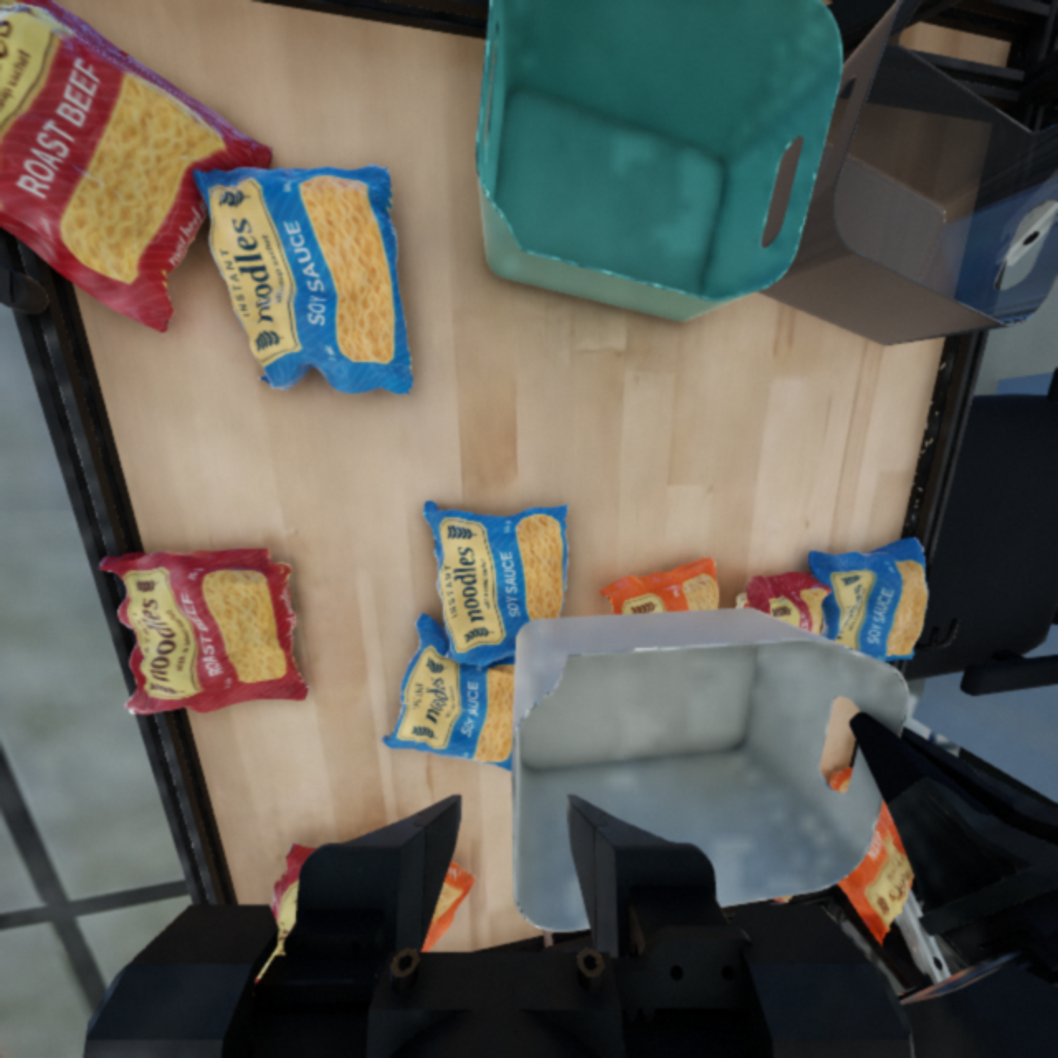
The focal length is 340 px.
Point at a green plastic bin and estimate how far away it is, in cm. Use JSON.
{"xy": [589, 138], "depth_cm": 25.0}
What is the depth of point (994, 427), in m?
0.604
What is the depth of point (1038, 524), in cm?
65.8
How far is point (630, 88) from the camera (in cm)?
23.1
